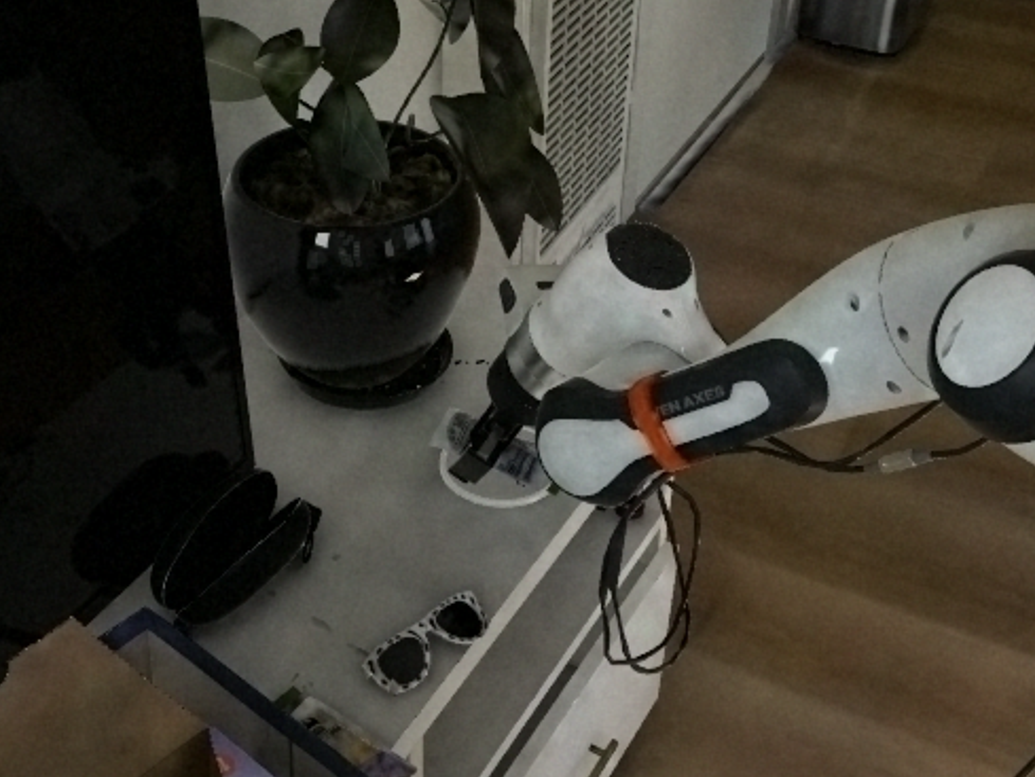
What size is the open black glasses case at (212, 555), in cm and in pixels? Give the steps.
Actual size ≈ 15.7 cm
Edge pixels: (152, 596), (300, 497)
Size in pixels = √((300 - 152)² + (596 - 497)²) = 178 px
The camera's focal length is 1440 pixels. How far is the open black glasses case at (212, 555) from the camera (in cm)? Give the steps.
Depth = focal length · actual size / size in pixels = 1440 · 15.7 / 178 = 127.0 cm
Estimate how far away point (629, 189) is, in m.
2.850
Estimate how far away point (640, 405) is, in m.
0.996
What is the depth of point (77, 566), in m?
1.119
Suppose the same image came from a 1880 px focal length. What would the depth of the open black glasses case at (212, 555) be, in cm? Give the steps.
Depth = focal length · actual size / size in pixels = 1880 · 15.7 / 178 = 165.8 cm
